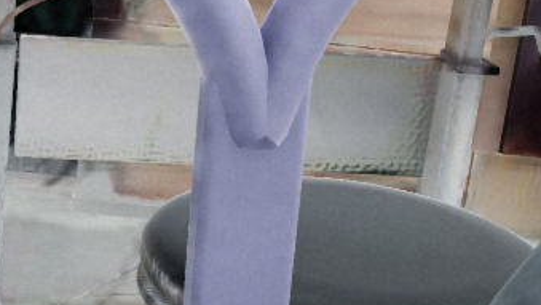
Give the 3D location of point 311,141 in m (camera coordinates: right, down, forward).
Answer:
(0.053, -0.014, 1.790)

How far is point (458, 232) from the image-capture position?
3.539ft

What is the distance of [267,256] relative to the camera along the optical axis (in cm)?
7.8

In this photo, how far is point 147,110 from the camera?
67.71 inches

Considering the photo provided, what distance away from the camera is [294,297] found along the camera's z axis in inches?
36.72

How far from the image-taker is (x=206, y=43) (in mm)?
71

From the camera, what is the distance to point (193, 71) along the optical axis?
1.715m

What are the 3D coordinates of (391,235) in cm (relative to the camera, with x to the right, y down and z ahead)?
(9.0, 6.2, 104.8)

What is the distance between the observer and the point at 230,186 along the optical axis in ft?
0.248

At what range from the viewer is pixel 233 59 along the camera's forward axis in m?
0.072

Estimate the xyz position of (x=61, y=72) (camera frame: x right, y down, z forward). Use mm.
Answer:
(-252, -96, 1674)

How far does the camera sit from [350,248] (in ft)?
3.329
